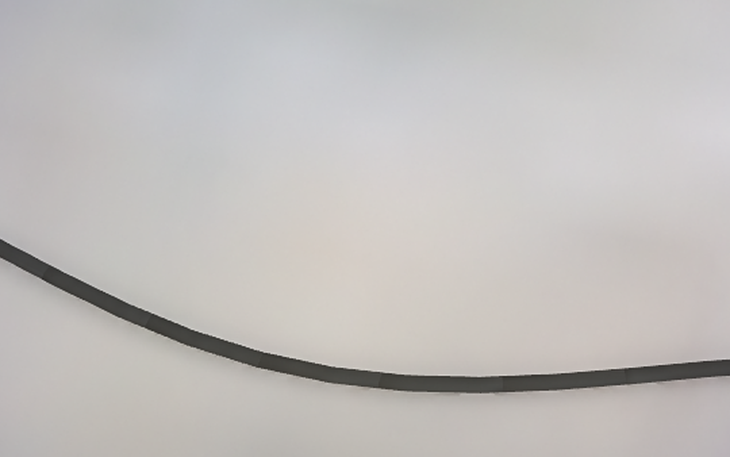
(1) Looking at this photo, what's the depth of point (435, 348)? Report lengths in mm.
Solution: about 615 mm
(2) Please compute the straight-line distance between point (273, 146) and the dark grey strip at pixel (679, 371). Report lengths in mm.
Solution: about 147 mm
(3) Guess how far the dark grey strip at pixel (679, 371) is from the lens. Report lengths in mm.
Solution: about 610 mm
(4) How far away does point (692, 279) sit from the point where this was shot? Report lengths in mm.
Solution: about 628 mm
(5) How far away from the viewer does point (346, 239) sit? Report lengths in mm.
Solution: about 635 mm
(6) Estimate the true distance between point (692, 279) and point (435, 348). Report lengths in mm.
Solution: about 83 mm
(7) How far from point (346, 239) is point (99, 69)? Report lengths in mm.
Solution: about 103 mm
